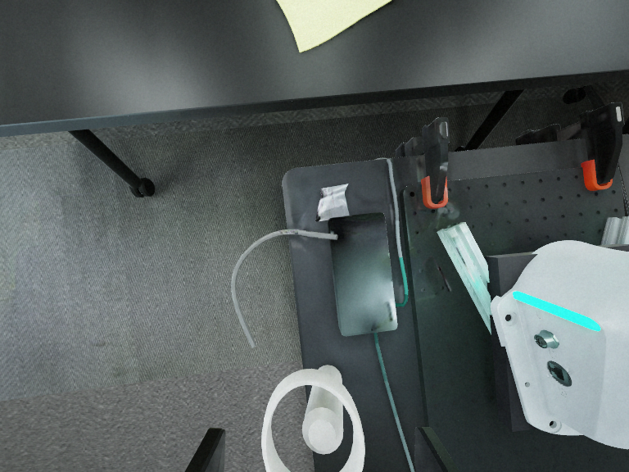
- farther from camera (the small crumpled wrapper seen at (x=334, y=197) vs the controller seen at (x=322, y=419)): The small crumpled wrapper
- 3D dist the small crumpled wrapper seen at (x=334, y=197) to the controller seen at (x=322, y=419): 0.235 metres
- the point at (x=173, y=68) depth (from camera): 0.334 metres
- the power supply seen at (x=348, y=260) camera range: 0.293 metres
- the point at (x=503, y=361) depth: 0.278 metres
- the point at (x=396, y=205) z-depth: 0.317 metres
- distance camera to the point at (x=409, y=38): 0.348 metres
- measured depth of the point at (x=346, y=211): 0.316 metres
